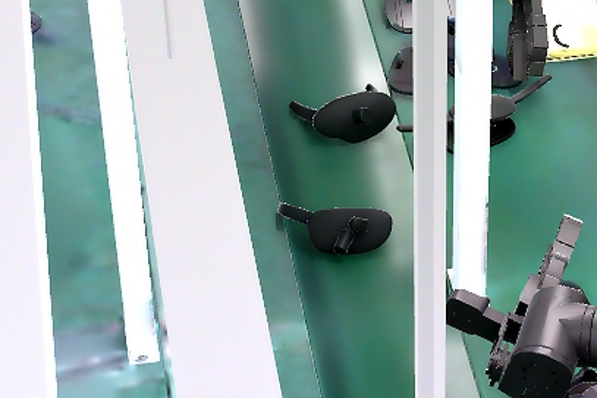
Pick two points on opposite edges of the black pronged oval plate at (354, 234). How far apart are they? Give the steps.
Physical size: about 6.7 cm
Edge pixels: (332, 254), (335, 208)
Size in the image = sqrt((335 - 332)^2 + (254 - 208)^2) = 46 px
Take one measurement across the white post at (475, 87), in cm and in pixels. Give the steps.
Physical size: about 4.9 cm
Edge pixels: (454, 87), (491, 88)
Size in the image = sqrt((491 - 454)^2 + (88 - 87)^2) = 37 px
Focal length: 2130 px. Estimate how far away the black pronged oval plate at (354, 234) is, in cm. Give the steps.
Depth = focal length * physical size / size in the image = 2130 * 6.7 / 46 = 310.2 cm
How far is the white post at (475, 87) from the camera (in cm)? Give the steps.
Depth = focal length * physical size / size in the image = 2130 * 4.9 / 37 = 282.1 cm
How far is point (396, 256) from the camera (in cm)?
312.5
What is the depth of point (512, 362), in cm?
253.1
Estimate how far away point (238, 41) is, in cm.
356.9
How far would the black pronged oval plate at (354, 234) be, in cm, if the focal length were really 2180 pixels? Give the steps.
Depth = focal length * physical size / size in the image = 2180 * 6.7 / 46 = 317.5 cm
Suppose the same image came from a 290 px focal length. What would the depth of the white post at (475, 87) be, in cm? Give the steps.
Depth = focal length * physical size / size in the image = 290 * 4.9 / 37 = 38.4 cm
